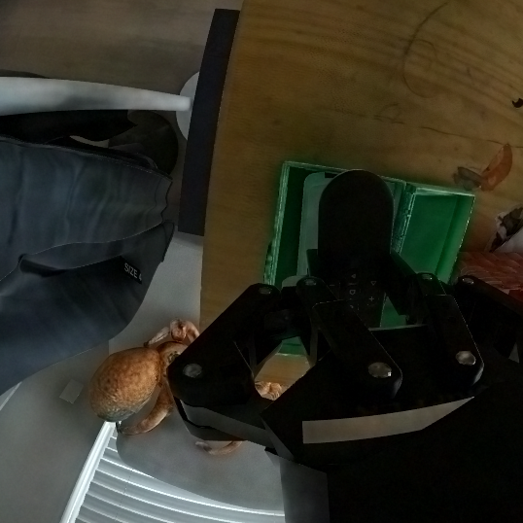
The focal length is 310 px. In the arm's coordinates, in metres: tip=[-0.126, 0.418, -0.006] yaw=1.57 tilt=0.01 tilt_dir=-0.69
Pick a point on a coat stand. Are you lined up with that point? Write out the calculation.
Coat stand: pixel (0, 103)
Going straight down, the gripper lands at: (333, 227)
Error right in the image ≈ -0.296 m
Error up in the image ≈ 0.130 m
Image right, in the arm's axes = (cos(yaw), sin(yaw)) = (cos(1.57), sin(1.57)) = (0.001, 1.000)
Image up, in the arm's axes = (-sin(yaw), cos(yaw)) = (-1.000, 0.001)
Move = error right × image right + error up × image up = -0.296 × (0.001, 1.000) + 0.130 × (-1.000, 0.001) = (-0.130, -0.296) m
New position = tip + move = (-0.126, 0.418) + (-0.130, -0.296) = (-0.256, 0.122) m
Distance to move = √((-0.130)² + (-0.296)²) = 0.323 m
Lined up (within 0.02 m)? 0.323 ≥ 0.02, so no
